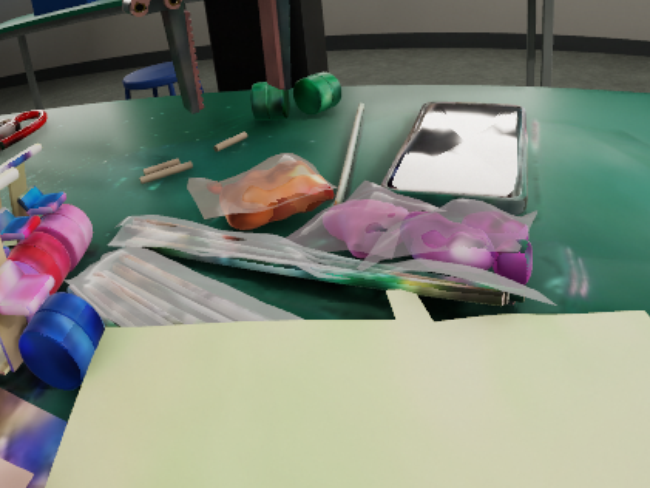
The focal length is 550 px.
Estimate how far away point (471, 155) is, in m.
0.33
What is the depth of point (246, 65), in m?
0.73
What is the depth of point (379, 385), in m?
0.18
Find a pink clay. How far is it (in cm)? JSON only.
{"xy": [360, 232], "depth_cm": 25.3}
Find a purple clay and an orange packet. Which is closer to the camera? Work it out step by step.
Purple clay: at (448, 238), depth ≈ 22.8 cm
Orange packet: at (274, 183), depth ≈ 28.0 cm
Compare the depths: 22.8 < 28.0
Closer: purple clay
